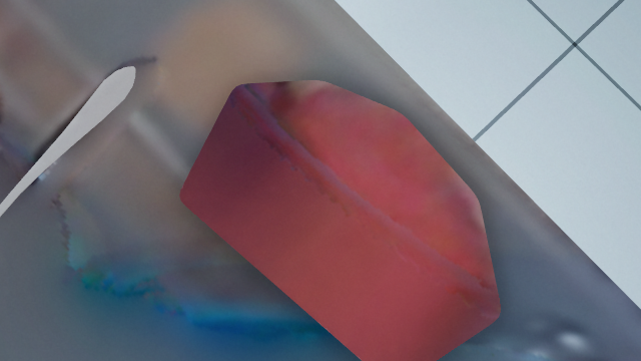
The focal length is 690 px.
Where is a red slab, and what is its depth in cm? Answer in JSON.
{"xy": [391, 275], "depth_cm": 26.2}
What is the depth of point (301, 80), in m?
0.277
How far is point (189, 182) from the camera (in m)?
0.274
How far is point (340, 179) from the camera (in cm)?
26.6
